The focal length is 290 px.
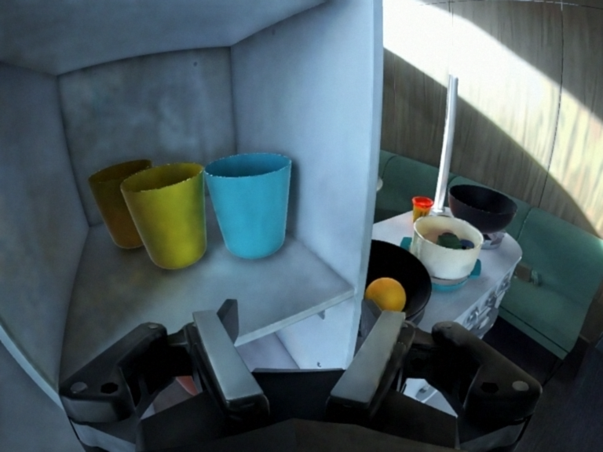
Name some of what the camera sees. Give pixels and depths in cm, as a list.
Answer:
- yellow cup (162, 202): 20.2 cm
- blue cup (260, 187): 21.7 cm
- cream pot (458, 264): 39.6 cm
- teal ring (478, 264): 44.3 cm
- black bowl (492, 209): 60.0 cm

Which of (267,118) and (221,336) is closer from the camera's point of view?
(221,336)

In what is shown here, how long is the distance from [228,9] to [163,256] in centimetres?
20.7

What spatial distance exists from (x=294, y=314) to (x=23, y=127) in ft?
0.903

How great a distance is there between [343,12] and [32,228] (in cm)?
27.6

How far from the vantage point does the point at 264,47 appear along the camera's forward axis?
249mm

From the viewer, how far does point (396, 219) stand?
2.196 ft

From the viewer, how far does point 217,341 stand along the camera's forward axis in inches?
3.27

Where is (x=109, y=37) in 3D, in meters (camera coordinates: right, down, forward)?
(-0.156, -0.154, 0.161)

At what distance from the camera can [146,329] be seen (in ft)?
0.327

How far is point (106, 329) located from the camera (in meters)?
0.174

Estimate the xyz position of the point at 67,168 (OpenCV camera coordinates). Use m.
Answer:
(-0.290, -0.072, 0.269)

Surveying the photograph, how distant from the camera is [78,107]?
0.261m

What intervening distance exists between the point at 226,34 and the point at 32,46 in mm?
197

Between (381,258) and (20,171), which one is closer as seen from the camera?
(20,171)

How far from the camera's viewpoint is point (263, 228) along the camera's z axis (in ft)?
0.783

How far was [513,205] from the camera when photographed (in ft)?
1.758

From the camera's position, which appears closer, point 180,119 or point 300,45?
point 300,45
